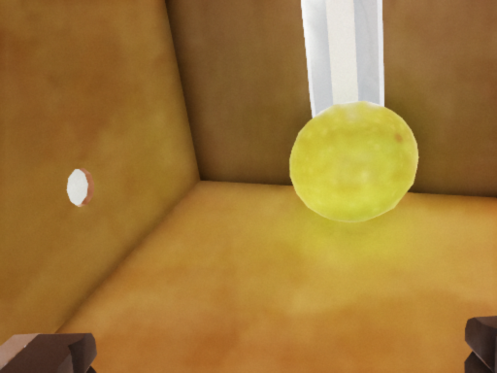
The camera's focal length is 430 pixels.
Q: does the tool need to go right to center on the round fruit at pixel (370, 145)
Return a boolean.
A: True
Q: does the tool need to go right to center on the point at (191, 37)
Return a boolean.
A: False
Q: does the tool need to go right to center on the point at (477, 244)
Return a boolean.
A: True
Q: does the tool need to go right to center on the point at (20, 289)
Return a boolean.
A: False
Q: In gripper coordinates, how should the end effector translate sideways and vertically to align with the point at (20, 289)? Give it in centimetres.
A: The gripper should go 8.8 centimetres left and 1.1 centimetres down.
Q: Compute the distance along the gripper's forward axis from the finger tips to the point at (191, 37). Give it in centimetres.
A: I'd say 15.6 centimetres.
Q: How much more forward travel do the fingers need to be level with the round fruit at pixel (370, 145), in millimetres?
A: Looks like 90 millimetres.
